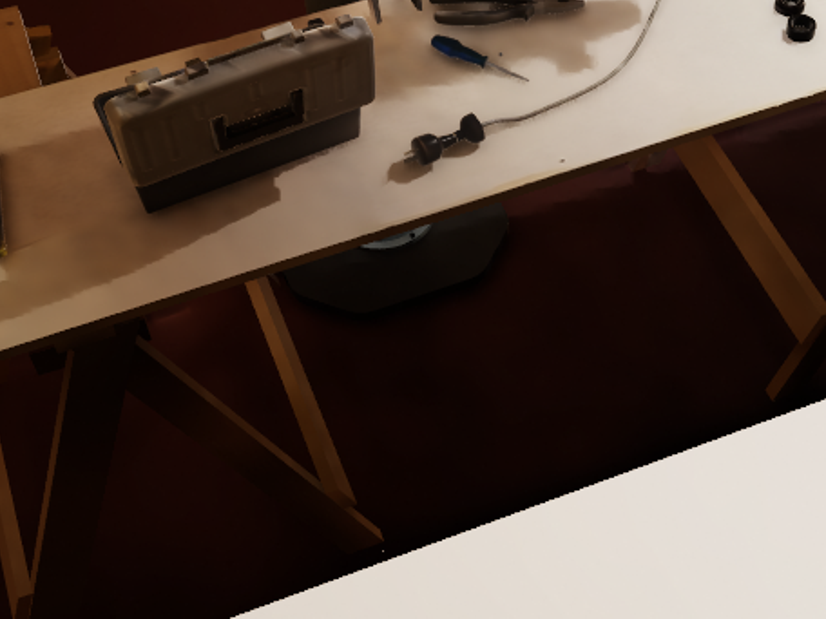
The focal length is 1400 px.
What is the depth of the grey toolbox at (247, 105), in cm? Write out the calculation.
Real size ≈ 31.4 cm
Endpoints: (116, 153), (374, 59)
Size in pixels = sqrt((374 - 116)^2 + (153 - 59)^2) = 275 px
Depth = focal length * real size / size in pixels = 1400 * 31.4 / 275 = 159.9 cm
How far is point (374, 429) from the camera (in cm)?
244.1
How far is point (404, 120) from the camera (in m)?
1.837
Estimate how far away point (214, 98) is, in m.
1.566
